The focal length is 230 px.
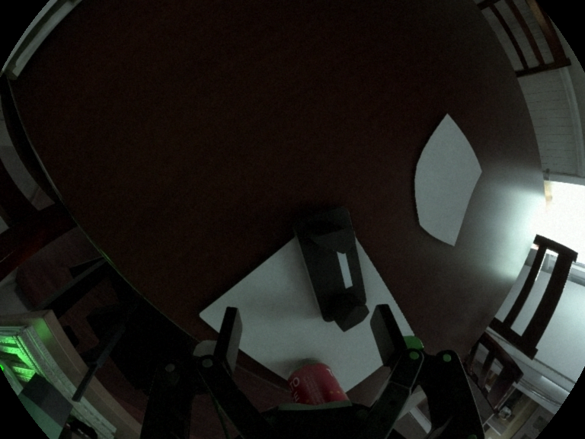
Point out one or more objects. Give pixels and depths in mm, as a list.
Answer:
- flat white sheet [444, 161]: 280 mm
- chair [484, 340]: 513 mm
- black rectangular block [337, 302]: 245 mm

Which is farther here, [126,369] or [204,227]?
[126,369]

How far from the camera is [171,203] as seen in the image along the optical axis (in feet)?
0.684

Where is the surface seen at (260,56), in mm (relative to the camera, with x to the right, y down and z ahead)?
(-35, -178, 201)

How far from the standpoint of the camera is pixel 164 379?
0.237ft

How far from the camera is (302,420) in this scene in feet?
0.209

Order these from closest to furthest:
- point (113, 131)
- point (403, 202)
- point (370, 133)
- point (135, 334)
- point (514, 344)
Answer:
point (113, 131), point (370, 133), point (403, 202), point (514, 344), point (135, 334)

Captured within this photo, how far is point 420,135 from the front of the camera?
26.5cm

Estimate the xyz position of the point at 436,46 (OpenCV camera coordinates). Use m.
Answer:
(0.248, -0.296, 0.249)

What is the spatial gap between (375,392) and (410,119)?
504 millimetres

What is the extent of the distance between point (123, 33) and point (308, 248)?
348mm

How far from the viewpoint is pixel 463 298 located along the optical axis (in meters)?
0.364

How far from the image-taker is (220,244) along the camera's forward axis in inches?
8.99

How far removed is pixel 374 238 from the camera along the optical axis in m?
0.273

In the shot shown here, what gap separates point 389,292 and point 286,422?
26.5cm

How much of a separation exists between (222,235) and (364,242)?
0.552 ft

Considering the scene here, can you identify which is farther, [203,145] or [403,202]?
[403,202]

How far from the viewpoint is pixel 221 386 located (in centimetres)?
7.6
